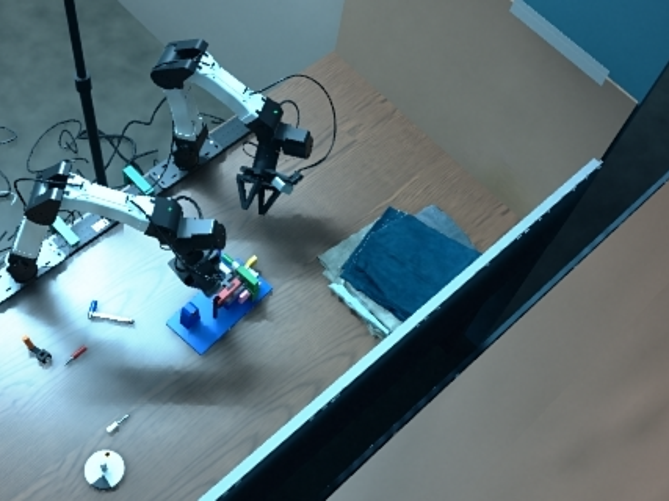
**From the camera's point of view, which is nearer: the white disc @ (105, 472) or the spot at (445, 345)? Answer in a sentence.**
Weighing the white disc @ (105, 472) against the spot at (445, 345) for camera distance, the nearer is the white disc @ (105, 472).

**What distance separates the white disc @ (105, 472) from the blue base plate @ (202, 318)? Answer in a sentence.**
In the real scene, the white disc @ (105, 472) and the blue base plate @ (202, 318) are separated by 0.43 meters, point to point.

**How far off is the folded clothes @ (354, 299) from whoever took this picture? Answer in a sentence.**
Looking through the camera, the folded clothes @ (354, 299) is about 2.31 meters away.

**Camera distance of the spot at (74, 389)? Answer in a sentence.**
The range from the camera to the spot at (74, 389) is 2.15 meters.

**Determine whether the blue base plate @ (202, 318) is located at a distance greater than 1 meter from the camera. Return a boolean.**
true

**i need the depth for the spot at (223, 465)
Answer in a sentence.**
The spot at (223, 465) sits 2.11 meters from the camera.

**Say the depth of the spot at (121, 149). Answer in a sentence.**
The depth of the spot at (121, 149) is 3.36 meters.

